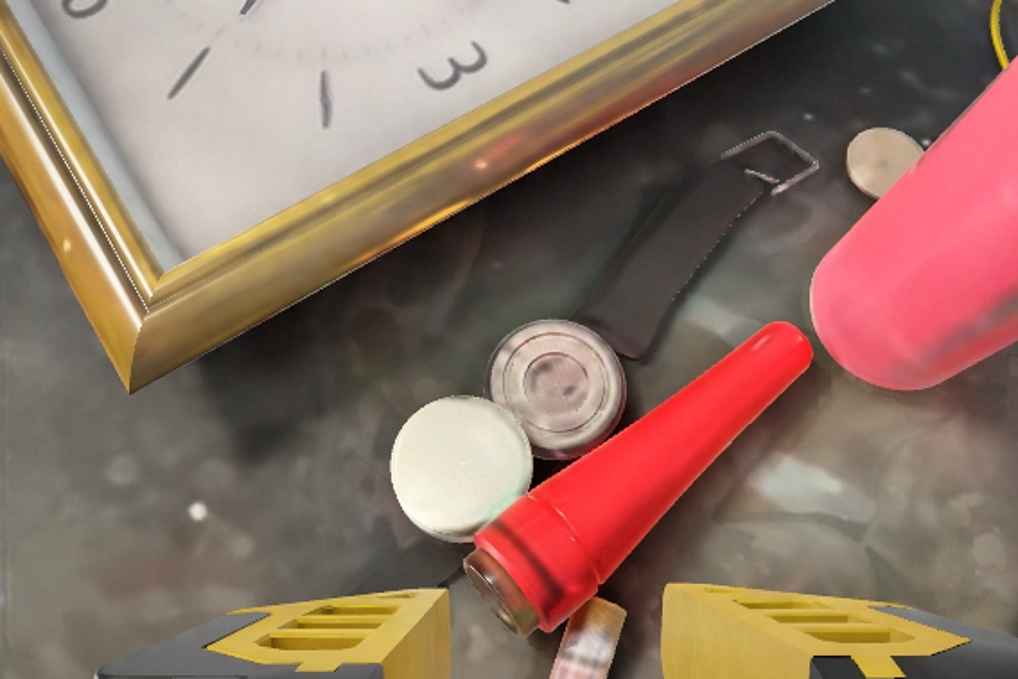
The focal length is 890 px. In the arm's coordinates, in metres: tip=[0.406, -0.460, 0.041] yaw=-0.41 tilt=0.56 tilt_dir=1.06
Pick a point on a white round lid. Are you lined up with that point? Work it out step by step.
White round lid: pixel (444, 464)
Spot straight below the gripper: (509, 641)
Error right in the image ≈ -0.019 m
Error up in the image ≈ 0.046 m
Image right, in the arm's axes = (cos(yaw), sin(yaw)) = (cos(-0.41), sin(-0.41)) = (0.917, -0.399)
Image up, in the arm's axes = (-sin(yaw), cos(yaw)) = (0.399, 0.917)
Move = error right × image right + error up × image up = -0.019 × (0.917, -0.399) + 0.046 × (0.399, 0.917) = (0.001, 0.050) m
New position = tip + move = (0.406, -0.460) + (0.001, 0.050) = (0.407, -0.410) m
Distance to move = √(0.001² + 0.050²) = 0.050 m
Lined up (within 0.02 m)? 0.050 ≥ 0.02, so no
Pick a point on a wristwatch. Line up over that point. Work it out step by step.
Wristwatch: pixel (550, 374)
Spot straight below the gripper: (509, 641)
Error right in the image ≈ 0.012 m
Error up in the image ≈ 0.075 m
Image right, in the arm's axes = (cos(yaw), sin(yaw)) = (cos(-0.41), sin(-0.41)) = (0.917, -0.399)
Image up, in the arm's axes = (-sin(yaw), cos(yaw)) = (0.399, 0.917)
Move = error right × image right + error up × image up = 0.012 × (0.917, -0.399) + 0.075 × (0.399, 0.917) = (0.041, 0.064) m
New position = tip + move = (0.406, -0.460) + (0.041, 0.064) = (0.447, -0.396) m
Distance to move = √(0.041² + 0.064²) = 0.076 m
Lined up already (within 0.02 m)? 0.076 ≥ 0.02, so no
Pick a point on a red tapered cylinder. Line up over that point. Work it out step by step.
Red tapered cylinder: pixel (625, 487)
Spot straight below the gripper: (509, 641)
Error right in the image ≈ 0.029 m
Error up in the image ≈ 0.038 m
Image right, in the arm's axes = (cos(yaw), sin(yaw)) = (cos(-0.41), sin(-0.41)) = (0.917, -0.399)
Image up, in the arm's axes = (-sin(yaw), cos(yaw)) = (0.399, 0.917)
Move = error right × image right + error up × image up = 0.029 × (0.917, -0.399) + 0.038 × (0.399, 0.917) = (0.042, 0.023) m
New position = tip + move = (0.406, -0.460) + (0.042, 0.023) = (0.448, -0.437) m
Distance to move = √(0.042² + 0.023²) = 0.048 m
Lined up already (within 0.02 m)? 0.048 ≥ 0.02, so no
